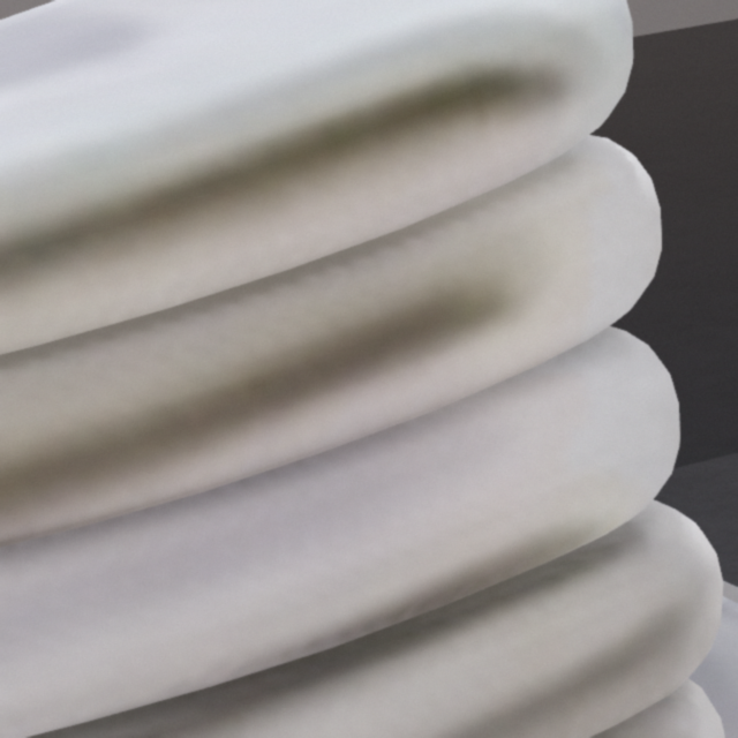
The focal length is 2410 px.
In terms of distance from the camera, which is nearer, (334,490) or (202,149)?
(202,149)

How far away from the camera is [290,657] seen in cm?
49.3

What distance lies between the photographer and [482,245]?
50.0 cm

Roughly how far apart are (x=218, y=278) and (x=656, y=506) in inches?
5.25

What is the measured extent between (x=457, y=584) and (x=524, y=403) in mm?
41

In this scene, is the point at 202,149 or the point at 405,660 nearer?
the point at 202,149

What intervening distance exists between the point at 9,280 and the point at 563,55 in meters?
0.125

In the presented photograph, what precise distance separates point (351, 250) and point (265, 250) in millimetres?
32

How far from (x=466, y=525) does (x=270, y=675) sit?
0.168 feet

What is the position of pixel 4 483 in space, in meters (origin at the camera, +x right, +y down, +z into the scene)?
(-0.069, 0.022, 0.458)

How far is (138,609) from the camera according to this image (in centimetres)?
47.1

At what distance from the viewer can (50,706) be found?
46.8cm

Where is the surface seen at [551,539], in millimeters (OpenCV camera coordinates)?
(39, 36, 512)

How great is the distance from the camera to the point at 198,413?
1.552 ft

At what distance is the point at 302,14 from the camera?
0.522 meters

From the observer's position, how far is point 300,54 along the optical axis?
484 millimetres

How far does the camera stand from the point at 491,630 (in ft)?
1.680

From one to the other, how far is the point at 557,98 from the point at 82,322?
10.9 centimetres

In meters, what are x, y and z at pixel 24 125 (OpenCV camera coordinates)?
(-0.068, -0.048, 0.473)

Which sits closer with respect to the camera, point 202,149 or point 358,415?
point 202,149

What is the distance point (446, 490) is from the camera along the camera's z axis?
498 mm
